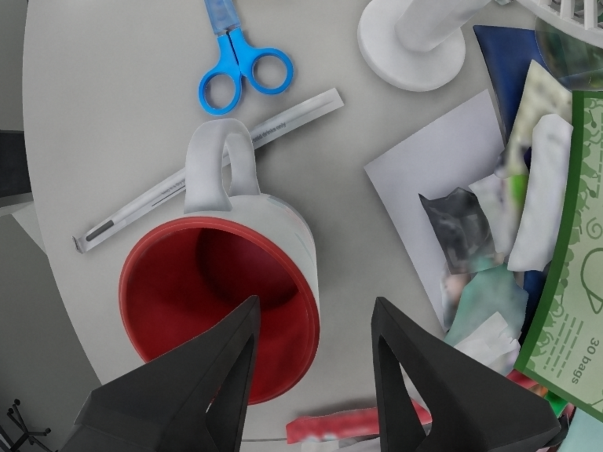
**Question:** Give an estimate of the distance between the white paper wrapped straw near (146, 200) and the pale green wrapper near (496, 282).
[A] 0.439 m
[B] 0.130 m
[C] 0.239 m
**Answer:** [C] 0.239 m

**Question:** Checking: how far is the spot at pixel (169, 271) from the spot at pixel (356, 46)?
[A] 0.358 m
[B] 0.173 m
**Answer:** [B] 0.173 m

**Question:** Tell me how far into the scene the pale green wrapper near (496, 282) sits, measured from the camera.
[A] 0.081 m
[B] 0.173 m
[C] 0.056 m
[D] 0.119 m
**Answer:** [B] 0.173 m

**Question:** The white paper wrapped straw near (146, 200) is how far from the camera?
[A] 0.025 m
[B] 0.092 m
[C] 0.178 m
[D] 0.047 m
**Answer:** [C] 0.178 m

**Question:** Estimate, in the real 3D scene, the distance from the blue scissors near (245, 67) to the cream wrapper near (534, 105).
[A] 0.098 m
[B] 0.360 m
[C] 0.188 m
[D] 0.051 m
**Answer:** [C] 0.188 m

